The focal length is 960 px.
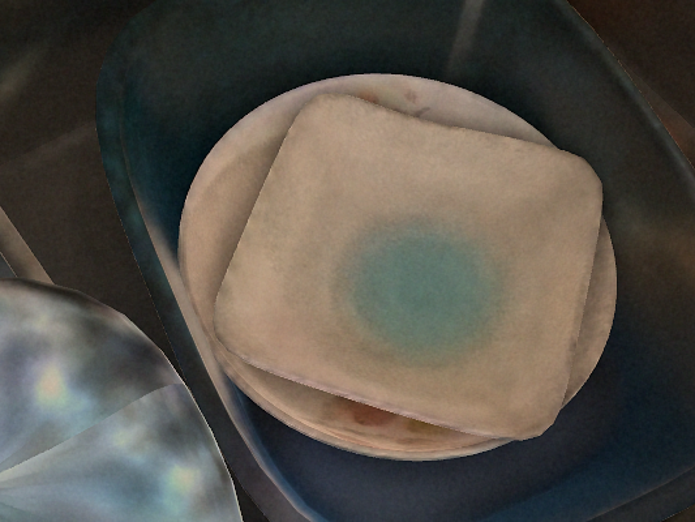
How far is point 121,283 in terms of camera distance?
484 millimetres

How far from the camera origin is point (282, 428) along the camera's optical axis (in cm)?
45.2

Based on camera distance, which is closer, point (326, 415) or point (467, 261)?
point (326, 415)

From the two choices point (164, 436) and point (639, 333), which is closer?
point (164, 436)

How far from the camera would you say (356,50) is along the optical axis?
1.691 feet

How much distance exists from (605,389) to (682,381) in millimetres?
51

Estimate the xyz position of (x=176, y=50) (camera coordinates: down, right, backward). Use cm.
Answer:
(-10.1, -8.2, -45.9)

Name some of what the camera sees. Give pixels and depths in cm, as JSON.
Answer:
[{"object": "sink rack", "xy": [24, 259], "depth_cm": 31.9}, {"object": "white square dish", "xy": [467, 309], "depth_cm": 47.2}]

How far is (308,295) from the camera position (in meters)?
0.468

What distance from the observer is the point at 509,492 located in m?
0.447

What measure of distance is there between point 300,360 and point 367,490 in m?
0.068

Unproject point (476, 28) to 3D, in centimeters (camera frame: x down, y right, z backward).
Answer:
(-12.3, 6.8, -50.9)

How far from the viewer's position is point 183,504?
0.242m

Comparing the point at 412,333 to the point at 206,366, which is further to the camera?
the point at 412,333

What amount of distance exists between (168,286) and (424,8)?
223 millimetres

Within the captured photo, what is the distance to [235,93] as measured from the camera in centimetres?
49.8

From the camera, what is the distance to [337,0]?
0.491 m

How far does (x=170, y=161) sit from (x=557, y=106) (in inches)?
7.79
